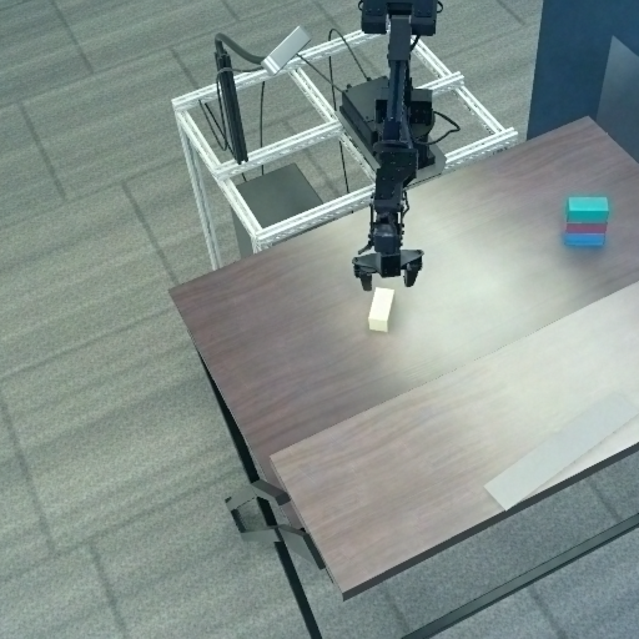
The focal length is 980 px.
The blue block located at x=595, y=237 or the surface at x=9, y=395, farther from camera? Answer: surface at x=9, y=395
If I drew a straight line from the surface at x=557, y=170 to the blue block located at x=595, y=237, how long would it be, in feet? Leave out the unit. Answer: 0.6
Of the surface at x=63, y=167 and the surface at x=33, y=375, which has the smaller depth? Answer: surface at x=33, y=375
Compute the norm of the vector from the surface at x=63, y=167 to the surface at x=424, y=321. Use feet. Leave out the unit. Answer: 5.4
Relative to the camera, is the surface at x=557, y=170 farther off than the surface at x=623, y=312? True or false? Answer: true
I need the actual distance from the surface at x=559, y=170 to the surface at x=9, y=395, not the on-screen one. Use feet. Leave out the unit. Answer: 4.6
